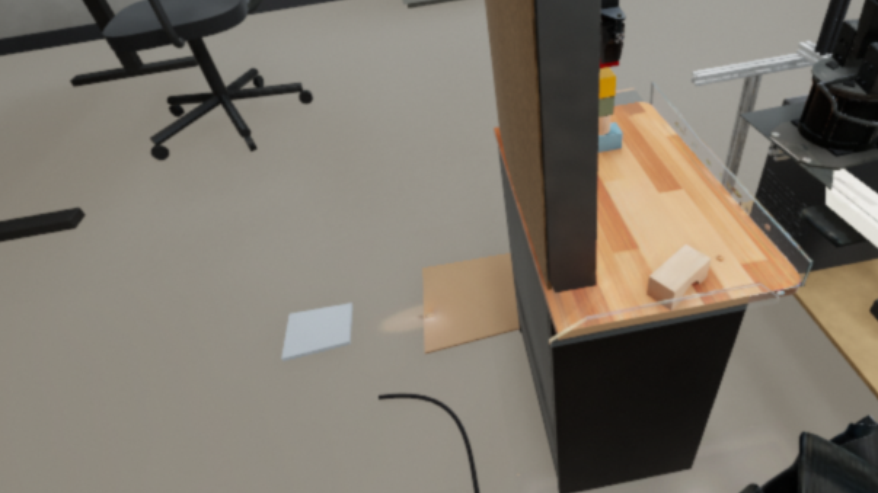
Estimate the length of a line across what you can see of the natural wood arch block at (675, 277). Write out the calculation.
Physical span ≈ 6.9 cm
Opposite edges: (652, 298), (703, 254)
Span in pixels = √((703 − 652)² + (298 − 254)²) = 67 px
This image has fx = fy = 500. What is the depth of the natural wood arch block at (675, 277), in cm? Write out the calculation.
Distance from the camera = focal length × physical span ÷ span in pixels = 500 × 6.9 ÷ 67 = 51.5 cm
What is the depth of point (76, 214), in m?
1.649
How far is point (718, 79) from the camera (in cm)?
89.2
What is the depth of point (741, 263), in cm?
52.7
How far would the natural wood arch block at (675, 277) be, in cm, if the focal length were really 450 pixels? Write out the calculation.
Distance from the camera = focal length × physical span ÷ span in pixels = 450 × 6.9 ÷ 67 = 46.3 cm
